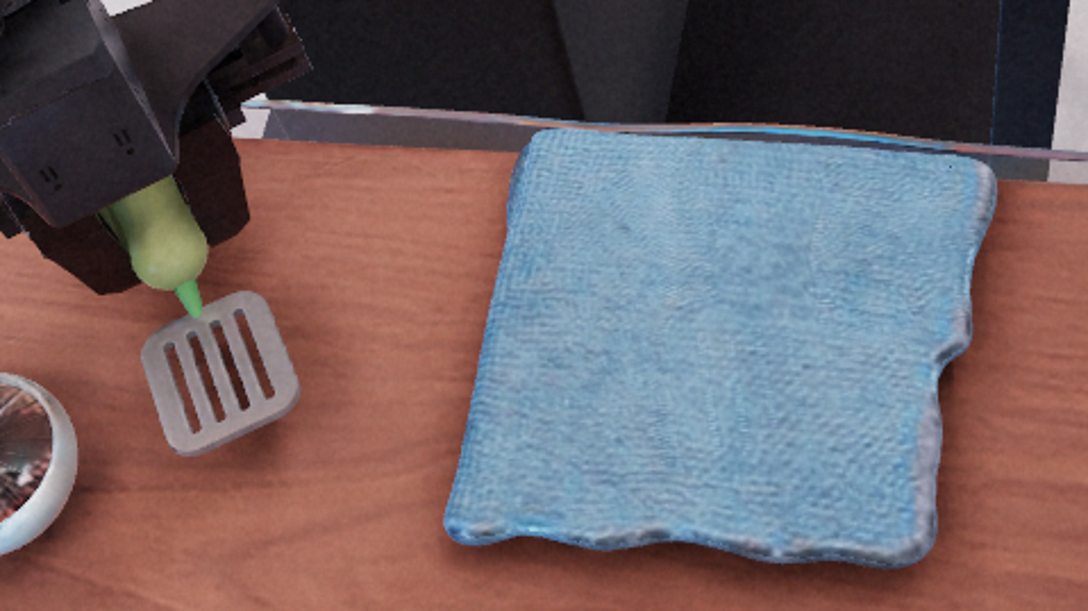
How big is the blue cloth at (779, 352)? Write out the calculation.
Physical size ≈ 10.2 cm
Endpoints: (484, 333), (946, 364)
Size in the image = √((946 − 484)² + (364 − 333)²) = 463 px
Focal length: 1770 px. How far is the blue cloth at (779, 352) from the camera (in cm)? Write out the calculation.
Depth = focal length × physical size / size in the image = 1770 × 10.2 / 463 = 39.0 cm
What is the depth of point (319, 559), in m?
0.402
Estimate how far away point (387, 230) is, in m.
0.440
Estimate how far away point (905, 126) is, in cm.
104.5
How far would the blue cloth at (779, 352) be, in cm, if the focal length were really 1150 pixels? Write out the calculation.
Depth = focal length × physical size / size in the image = 1150 × 10.2 / 463 = 25.3 cm
